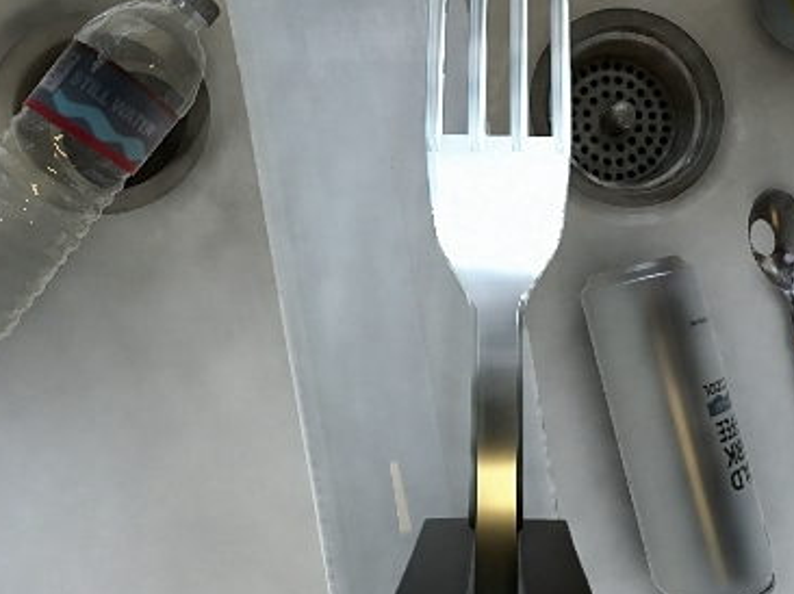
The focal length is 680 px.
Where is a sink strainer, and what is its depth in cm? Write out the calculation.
Position in the image: (643, 120)
Edges: (635, 33), (635, 190)
Size in the image = 190 - 33 = 157 px
Physical size: about 8.7 cm
Depth = focal length * physical size / size in the image = 680 * 8.7 / 157 = 37.7 cm
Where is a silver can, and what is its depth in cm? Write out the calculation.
Position in the image: (667, 436)
Edges: (620, 454), (737, 424)
Size in the image = sqrt((737 - 620)^2 + (454 - 424)^2) = 121 px
Physical size: about 5.4 cm
Depth = focal length * physical size / size in the image = 680 * 5.4 / 121 = 30.3 cm
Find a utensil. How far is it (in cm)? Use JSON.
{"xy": [500, 237], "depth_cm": 9.8}
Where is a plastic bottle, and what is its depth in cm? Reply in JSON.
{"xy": [61, 185], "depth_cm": 32.3}
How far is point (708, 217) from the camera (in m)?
0.37
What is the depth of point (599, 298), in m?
0.31
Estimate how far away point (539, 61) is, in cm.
36.3
